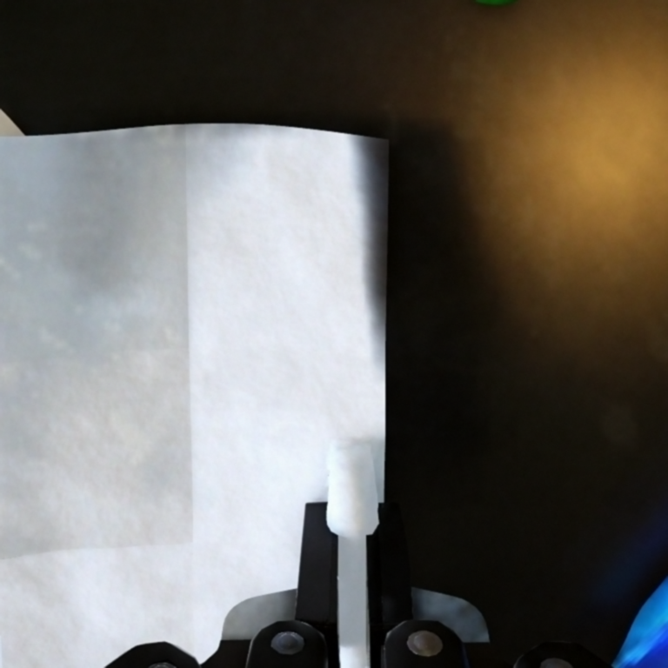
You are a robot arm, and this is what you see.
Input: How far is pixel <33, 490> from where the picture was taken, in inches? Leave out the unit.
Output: 6
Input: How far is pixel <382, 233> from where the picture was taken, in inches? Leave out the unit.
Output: 6
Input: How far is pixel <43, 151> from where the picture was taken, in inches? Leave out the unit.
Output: 6
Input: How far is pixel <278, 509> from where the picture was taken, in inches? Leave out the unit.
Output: 6
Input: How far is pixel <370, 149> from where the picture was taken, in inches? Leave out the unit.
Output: 6
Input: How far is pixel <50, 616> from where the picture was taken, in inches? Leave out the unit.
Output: 7
